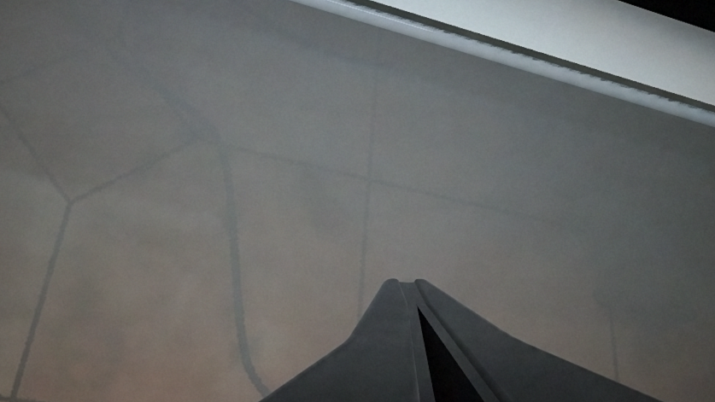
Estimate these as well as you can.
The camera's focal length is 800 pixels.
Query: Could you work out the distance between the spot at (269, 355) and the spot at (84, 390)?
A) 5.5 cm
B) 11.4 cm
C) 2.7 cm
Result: B)
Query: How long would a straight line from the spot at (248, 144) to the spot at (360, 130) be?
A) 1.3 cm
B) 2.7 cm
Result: B)
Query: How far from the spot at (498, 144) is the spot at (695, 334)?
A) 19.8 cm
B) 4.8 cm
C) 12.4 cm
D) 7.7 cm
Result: C)
